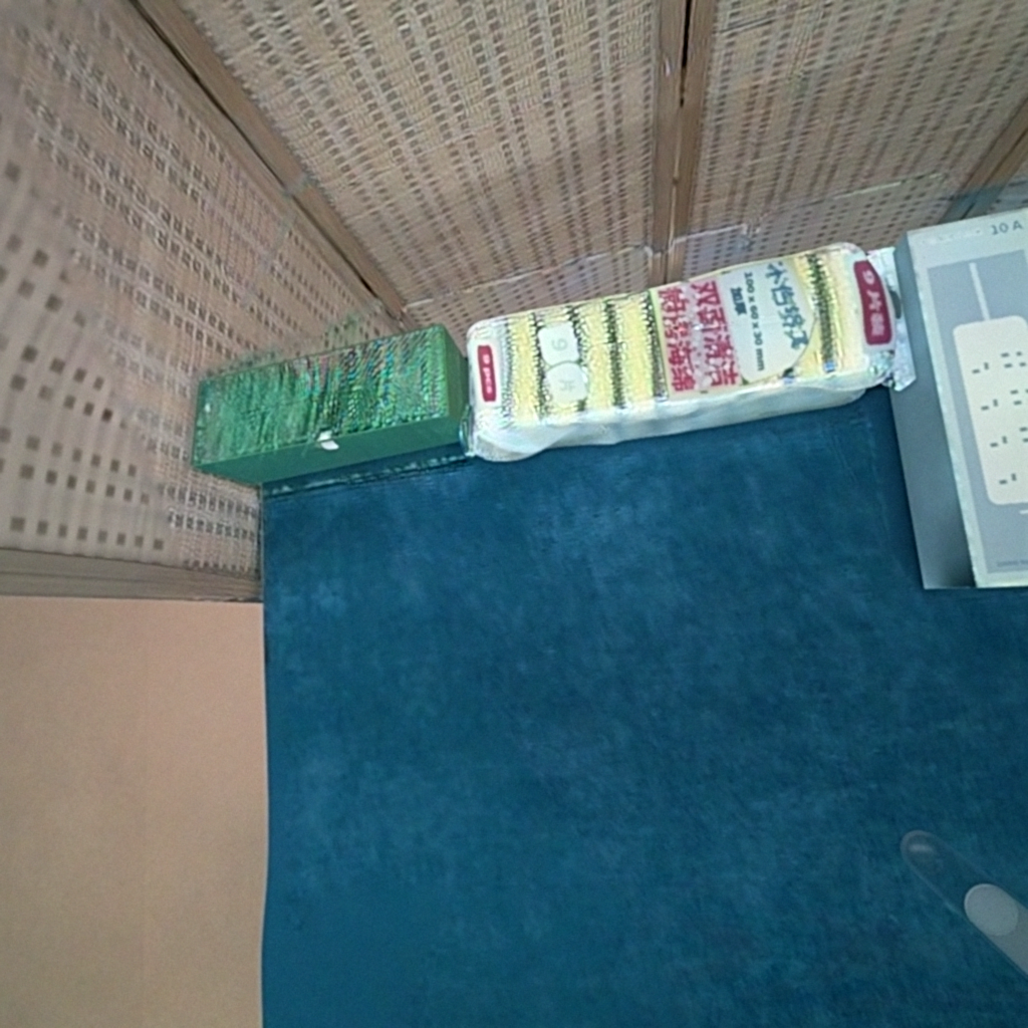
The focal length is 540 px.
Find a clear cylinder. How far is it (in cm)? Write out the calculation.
Location: (981, 892)
Opposite edges: (959, 914), (992, 878)
Apparent size = √((992 − 959)² + (914 − 878)²) = 49 px
Actual size ≈ 2.0 cm
Depth = focal length × actual size / apparent size = 540 × 2.0 / 49 = 22.0 cm
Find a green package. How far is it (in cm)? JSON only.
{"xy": [431, 431], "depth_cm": 46.9}
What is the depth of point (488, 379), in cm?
44.5
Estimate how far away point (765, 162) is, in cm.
81.2
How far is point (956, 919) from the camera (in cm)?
36.9
